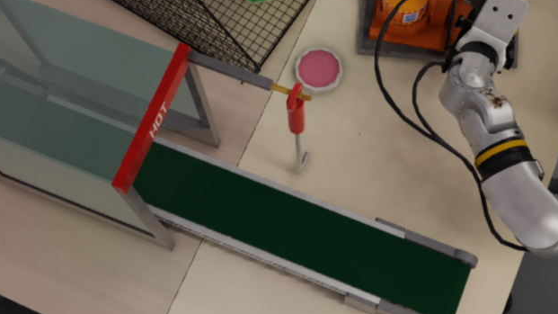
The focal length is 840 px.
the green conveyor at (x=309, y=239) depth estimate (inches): 42
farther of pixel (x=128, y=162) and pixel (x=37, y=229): pixel (x=37, y=229)
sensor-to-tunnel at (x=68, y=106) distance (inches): 35
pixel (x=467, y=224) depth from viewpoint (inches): 45
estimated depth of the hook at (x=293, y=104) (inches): 35
